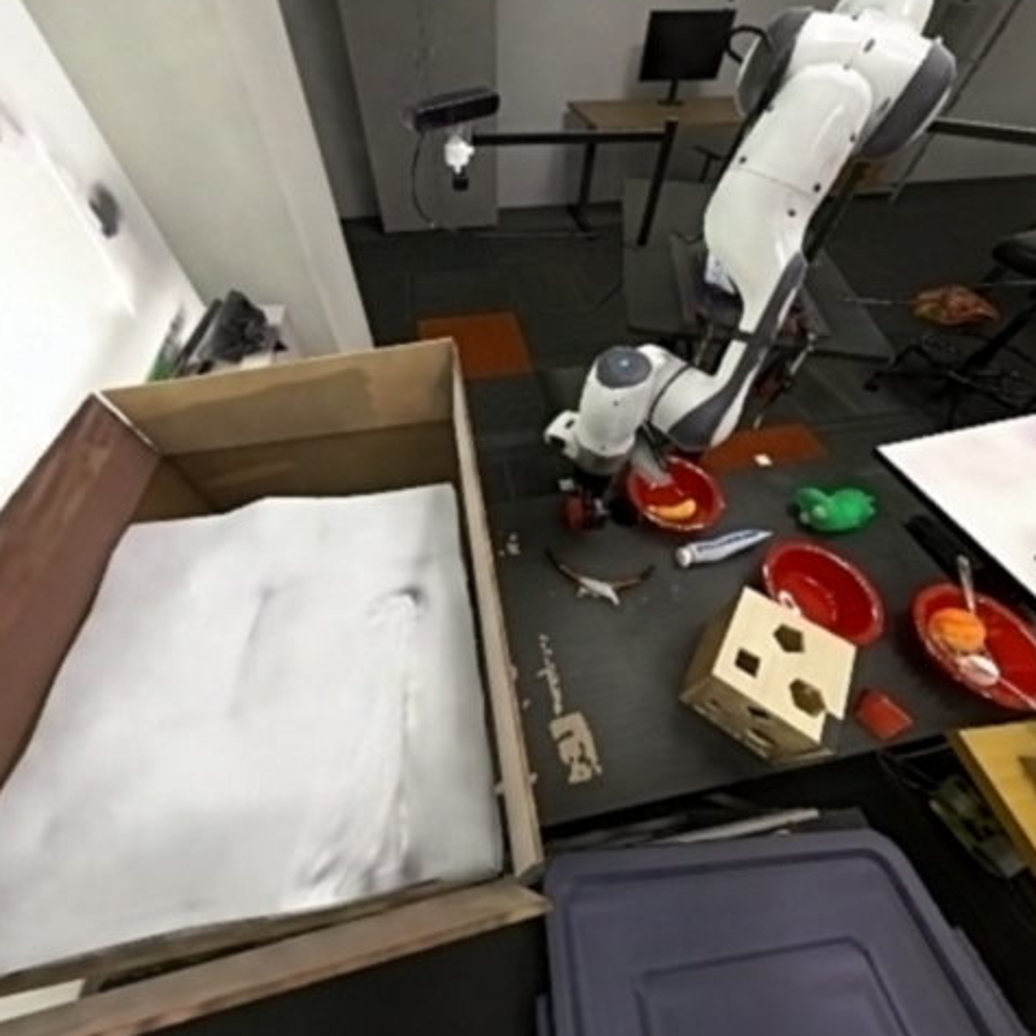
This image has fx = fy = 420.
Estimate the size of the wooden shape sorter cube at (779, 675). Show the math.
Actual size ≈ 19.7 cm
Edge pixels: (742, 743), (809, 622)
Size in pixels = √((809 − 742)² + (743 − 622)²) = 138 px
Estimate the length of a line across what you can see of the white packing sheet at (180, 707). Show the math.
Actual size ≈ 40.2 cm
Edge pixels: (144, 523), (225, 928)
Size in pixels = √((225 − 144)² + (928 − 523)²) = 413 px
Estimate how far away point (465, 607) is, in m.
0.419
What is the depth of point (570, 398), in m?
2.119
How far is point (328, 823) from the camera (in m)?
0.329
